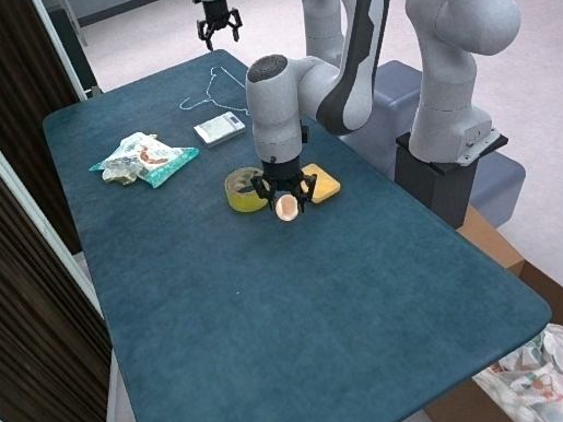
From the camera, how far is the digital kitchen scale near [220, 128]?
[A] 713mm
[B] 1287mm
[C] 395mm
[B] 1287mm
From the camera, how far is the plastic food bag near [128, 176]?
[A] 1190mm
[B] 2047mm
[A] 1190mm
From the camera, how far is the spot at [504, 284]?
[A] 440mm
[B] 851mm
[B] 851mm
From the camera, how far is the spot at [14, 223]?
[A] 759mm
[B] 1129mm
[B] 1129mm
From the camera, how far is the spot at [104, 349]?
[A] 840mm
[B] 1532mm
[B] 1532mm
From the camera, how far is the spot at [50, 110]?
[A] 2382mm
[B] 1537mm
[B] 1537mm
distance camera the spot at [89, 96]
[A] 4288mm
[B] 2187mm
[B] 2187mm
